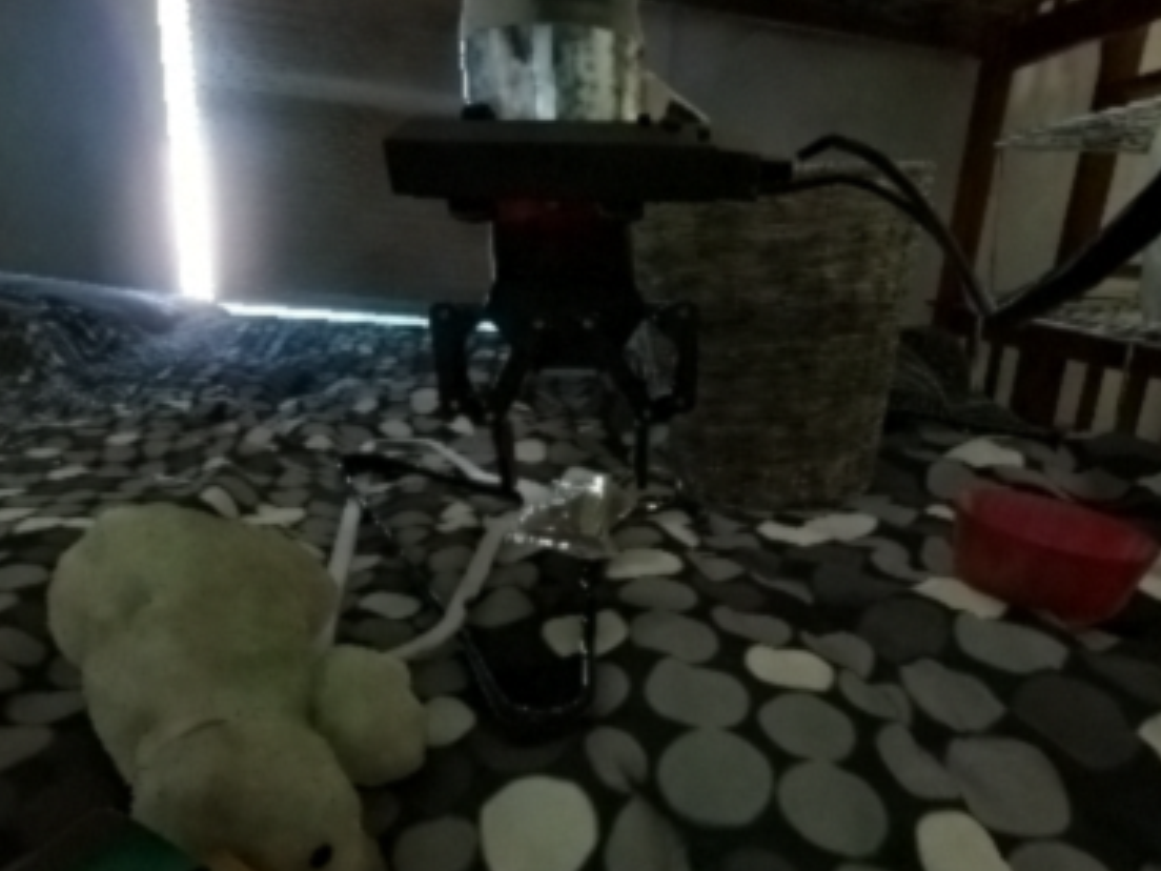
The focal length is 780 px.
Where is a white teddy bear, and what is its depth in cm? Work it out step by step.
Location: (282, 743)
Endpoints: (47, 595), (399, 779)
Size in pixels = √((399 - 47)² + (779 - 595)²) = 397 px
Physical size ≈ 13.5 cm
Distance from the camera = focal length × physical size / size in pixels = 780 × 13.5 / 397 = 26.5 cm
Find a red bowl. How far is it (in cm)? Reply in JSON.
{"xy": [1026, 553], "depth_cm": 43.0}
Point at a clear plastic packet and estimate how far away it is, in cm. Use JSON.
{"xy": [559, 522], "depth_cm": 42.7}
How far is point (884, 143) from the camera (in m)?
1.712
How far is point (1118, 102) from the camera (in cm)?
137.8
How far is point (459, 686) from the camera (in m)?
0.350
